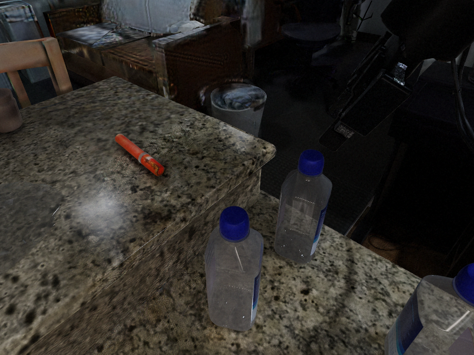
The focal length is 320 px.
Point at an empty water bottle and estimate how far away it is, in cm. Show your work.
Position in the image: (305, 196)
Endpoints: (278, 208), (323, 219)
Size in the image = √((323 − 278)² + (219 − 208)²) = 46 px
True size ≈ 6.2 cm
Depth = focal length × true size / size in the image = 320 × 6.2 / 46 = 43.1 cm
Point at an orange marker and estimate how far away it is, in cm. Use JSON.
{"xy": [139, 154], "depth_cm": 48.9}
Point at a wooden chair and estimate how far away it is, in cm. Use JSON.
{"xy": [49, 49], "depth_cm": 77.0}
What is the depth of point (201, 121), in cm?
60.0
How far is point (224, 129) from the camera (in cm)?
57.5
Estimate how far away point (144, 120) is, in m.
0.61
